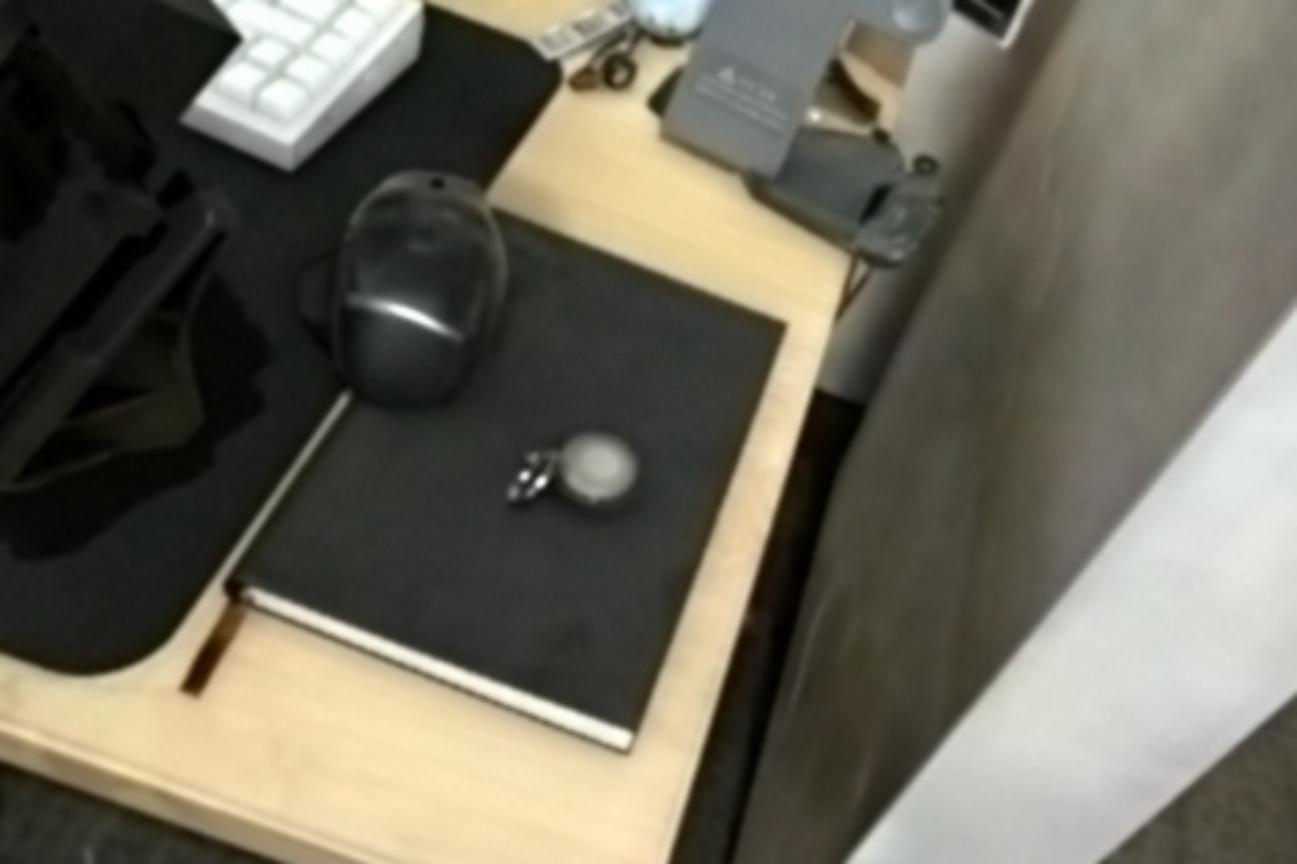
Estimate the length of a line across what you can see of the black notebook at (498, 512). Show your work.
Real span: about 14.9 cm
Opposite edges: (318, 441), (693, 589)
Span in the image = sqrt((693 - 318)^2 + (589 - 441)^2) = 403 px
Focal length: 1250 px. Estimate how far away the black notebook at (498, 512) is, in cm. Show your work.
Distance from the camera = focal length * real span / span in the image = 1250 * 14.9 / 403 = 46.2 cm
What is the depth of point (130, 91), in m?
0.27
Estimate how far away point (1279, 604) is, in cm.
49.3
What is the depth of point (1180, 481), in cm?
46.1
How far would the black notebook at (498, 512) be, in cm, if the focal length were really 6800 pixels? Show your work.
Distance from the camera = focal length * real span / span in the image = 6800 * 14.9 / 403 = 251.4 cm
